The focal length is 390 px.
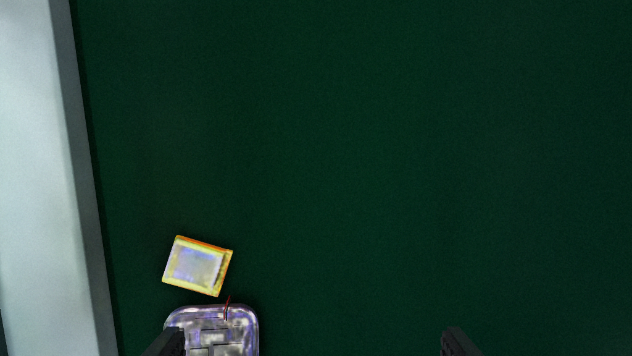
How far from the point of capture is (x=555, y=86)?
0.232 m

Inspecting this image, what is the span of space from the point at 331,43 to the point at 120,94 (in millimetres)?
116

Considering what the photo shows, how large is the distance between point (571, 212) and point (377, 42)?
15.5cm

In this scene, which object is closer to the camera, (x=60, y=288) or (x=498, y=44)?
(x=60, y=288)

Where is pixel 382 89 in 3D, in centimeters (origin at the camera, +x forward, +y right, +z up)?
(22.2, 3.7, 4.9)

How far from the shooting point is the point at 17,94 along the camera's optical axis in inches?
7.30

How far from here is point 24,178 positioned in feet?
0.616

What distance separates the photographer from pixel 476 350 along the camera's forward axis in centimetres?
12.8

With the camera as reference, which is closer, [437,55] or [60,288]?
[60,288]

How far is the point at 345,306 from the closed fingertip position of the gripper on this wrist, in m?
0.069

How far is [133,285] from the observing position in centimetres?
21.5

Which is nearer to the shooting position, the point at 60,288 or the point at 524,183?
the point at 60,288

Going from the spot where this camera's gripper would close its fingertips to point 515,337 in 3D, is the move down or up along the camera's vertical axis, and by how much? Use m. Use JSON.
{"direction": "down", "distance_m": 0.032}

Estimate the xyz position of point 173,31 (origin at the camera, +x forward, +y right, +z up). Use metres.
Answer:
(0.209, -0.075, 0.078)

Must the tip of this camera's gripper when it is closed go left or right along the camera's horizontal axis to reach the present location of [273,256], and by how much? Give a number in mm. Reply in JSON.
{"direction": "left", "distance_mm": 23}

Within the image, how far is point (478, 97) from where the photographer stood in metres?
0.228

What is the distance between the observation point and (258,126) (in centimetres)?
21.6

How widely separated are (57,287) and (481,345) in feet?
0.771

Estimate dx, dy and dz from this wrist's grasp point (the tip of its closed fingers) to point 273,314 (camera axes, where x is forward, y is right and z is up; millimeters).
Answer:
(62, -23, -13)

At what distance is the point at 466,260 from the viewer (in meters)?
0.233

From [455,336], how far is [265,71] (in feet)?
0.515

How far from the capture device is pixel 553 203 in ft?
0.775

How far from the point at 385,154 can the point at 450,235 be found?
61 mm

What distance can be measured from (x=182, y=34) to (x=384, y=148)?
126 mm

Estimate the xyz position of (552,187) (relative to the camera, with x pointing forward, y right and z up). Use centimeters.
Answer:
(23.5, 14.1, -0.6)
